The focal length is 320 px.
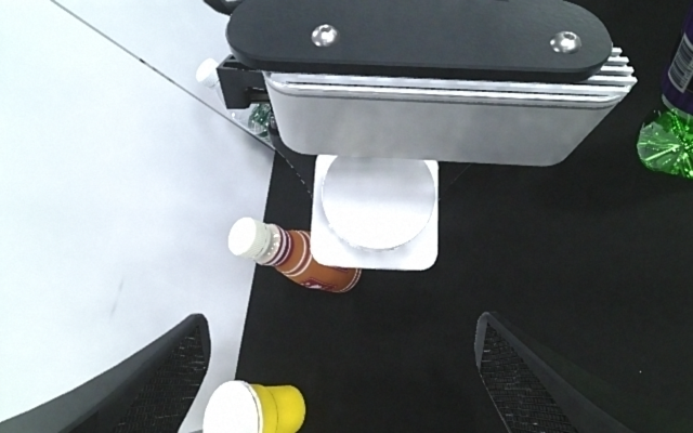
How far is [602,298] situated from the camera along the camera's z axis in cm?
26.0

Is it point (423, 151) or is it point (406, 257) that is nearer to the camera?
point (423, 151)

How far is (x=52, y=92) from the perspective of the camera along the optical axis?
29.7 cm

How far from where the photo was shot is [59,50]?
303 mm

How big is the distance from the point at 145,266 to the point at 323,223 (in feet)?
1.015

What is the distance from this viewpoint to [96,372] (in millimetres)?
306

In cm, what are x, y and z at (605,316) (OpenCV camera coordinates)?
(20.7, 8.0, 25.5)

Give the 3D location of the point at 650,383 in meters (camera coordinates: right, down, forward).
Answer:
(0.220, 0.121, 0.231)

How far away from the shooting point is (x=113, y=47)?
13.52 inches

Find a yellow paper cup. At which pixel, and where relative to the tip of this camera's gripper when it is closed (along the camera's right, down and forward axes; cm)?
(277, 415), offset (-6.8, 15.9, 20.3)

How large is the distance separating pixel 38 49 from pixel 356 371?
1.438ft

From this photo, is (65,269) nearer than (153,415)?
No

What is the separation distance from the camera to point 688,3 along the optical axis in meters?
0.293

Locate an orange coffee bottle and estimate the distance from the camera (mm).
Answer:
(258,246), 261 mm

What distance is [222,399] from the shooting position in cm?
33.7

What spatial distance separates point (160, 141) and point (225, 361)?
0.960 ft

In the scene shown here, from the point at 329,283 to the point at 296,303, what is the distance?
0.108 metres

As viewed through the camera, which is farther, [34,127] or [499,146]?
[34,127]

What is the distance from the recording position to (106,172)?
0.328 metres
